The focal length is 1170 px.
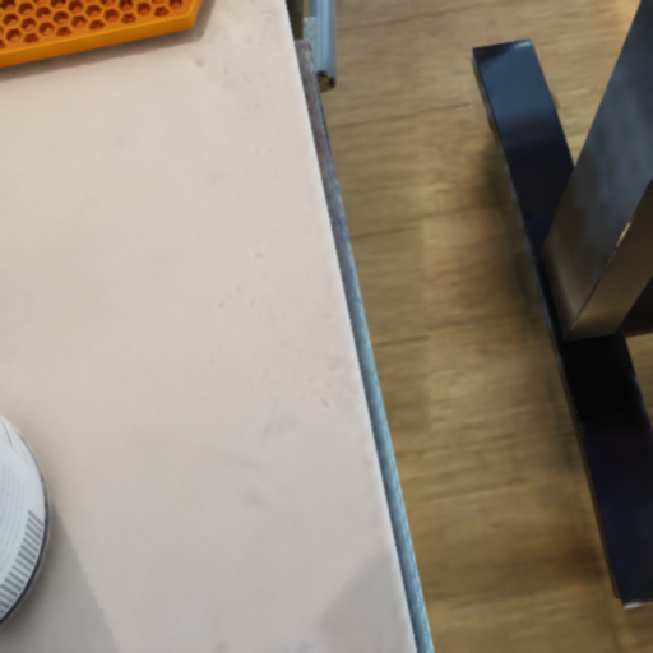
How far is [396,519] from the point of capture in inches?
15.26

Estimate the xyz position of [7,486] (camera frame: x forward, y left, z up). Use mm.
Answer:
(269, 74, -37)

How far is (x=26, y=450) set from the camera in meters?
0.31

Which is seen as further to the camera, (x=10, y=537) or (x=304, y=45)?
(x=304, y=45)

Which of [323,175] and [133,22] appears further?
[323,175]

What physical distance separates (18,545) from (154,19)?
16.8 cm

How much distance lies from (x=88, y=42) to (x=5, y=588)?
16.9 cm

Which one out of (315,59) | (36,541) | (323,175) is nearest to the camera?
(36,541)

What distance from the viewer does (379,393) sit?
40.6cm

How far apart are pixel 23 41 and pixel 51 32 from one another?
10 millimetres

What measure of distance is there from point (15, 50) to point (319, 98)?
13.0cm

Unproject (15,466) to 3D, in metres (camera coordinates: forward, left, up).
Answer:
(0.280, 0.075, -0.034)

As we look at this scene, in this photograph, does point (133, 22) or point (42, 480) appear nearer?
point (42, 480)

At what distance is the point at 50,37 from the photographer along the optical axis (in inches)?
14.08

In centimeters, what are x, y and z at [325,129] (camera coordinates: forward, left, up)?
(44.3, 0.0, 7.5)

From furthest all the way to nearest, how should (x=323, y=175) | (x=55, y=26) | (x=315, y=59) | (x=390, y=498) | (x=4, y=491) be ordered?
(x=315, y=59)
(x=323, y=175)
(x=390, y=498)
(x=55, y=26)
(x=4, y=491)

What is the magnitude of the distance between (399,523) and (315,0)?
61.2cm

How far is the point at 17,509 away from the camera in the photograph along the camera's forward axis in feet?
0.92

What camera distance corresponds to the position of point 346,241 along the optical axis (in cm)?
42.5

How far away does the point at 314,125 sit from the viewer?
441mm

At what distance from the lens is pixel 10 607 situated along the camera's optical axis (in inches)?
11.79

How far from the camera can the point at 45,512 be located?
30.9 centimetres

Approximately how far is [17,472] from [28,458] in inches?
0.94
